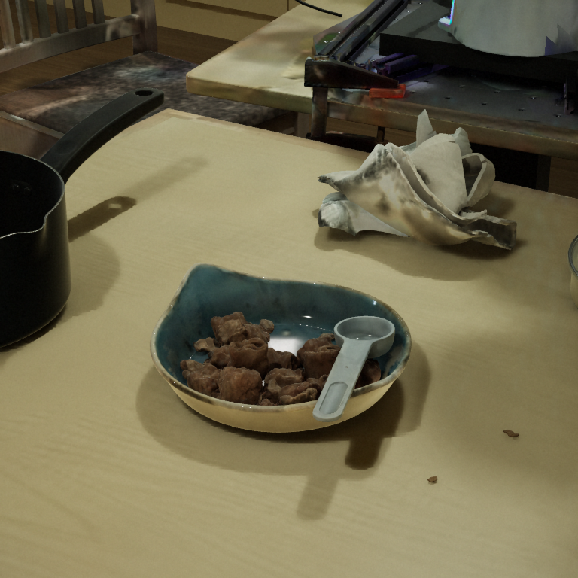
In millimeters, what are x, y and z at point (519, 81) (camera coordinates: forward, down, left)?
(1454, -225, -250)

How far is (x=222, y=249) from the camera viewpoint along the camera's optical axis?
114.6cm

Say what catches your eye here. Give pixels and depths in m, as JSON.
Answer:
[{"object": "grey measuring spoon", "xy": [336, 397], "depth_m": 0.843}]

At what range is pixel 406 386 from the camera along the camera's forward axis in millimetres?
948

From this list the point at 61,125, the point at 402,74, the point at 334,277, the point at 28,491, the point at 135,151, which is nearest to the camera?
the point at 28,491

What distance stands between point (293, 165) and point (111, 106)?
0.210m

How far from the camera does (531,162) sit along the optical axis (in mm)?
1481

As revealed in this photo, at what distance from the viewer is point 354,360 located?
2.911ft

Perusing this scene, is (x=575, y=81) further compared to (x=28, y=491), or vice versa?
(x=575, y=81)

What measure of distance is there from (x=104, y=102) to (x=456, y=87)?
1.148m

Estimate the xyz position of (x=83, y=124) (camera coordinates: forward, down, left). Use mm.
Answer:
(1163, -143, 179)

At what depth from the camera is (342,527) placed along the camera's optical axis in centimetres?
80.5

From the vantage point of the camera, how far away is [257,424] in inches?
34.46

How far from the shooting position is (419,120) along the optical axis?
1.198 m

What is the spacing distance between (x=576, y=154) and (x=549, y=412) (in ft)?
1.585

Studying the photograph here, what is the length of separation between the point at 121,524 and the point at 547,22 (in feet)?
2.640

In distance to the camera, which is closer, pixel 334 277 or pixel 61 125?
pixel 334 277

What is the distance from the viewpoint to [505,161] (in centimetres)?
149.5
